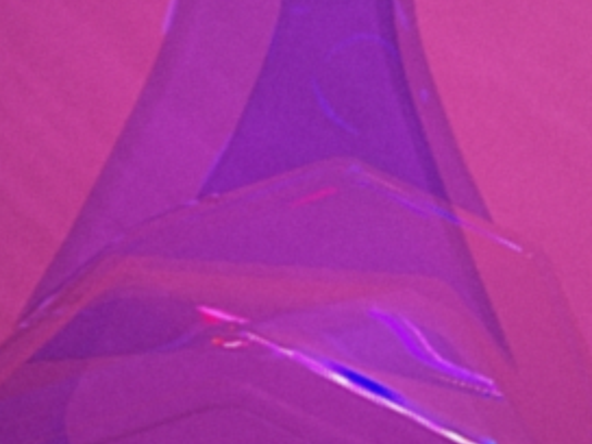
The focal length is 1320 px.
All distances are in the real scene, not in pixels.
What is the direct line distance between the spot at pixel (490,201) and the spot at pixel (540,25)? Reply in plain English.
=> Around 3.0 centimeters, point to point.
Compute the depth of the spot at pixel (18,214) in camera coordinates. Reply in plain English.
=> Roughly 22.8 centimeters from the viewpoint.
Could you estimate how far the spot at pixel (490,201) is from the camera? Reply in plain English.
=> Estimated at 21.8 centimeters.
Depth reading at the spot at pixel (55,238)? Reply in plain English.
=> It's 22.8 centimeters away.
